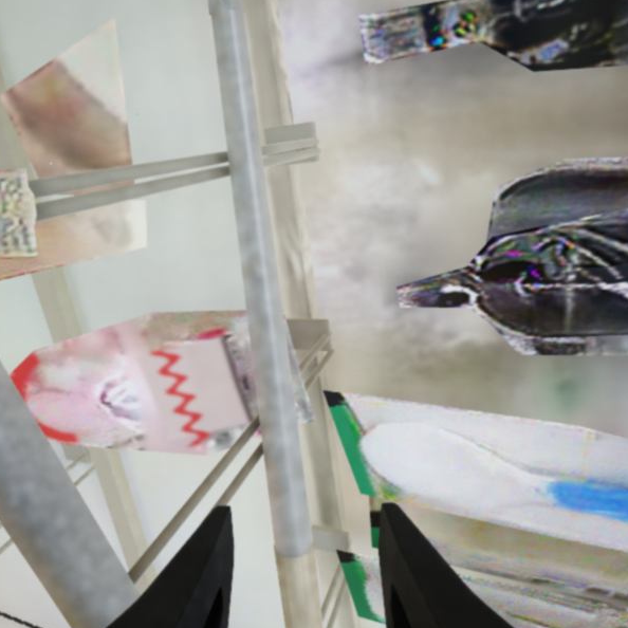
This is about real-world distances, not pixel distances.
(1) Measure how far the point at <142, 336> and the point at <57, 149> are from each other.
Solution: About 12.3 centimeters apart.
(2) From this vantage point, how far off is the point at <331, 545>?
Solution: About 44.0 centimeters.
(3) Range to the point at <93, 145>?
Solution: Estimated at 22.1 centimeters.
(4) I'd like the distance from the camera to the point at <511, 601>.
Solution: Depth: 32.3 centimeters.
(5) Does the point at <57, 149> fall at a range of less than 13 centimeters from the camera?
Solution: no
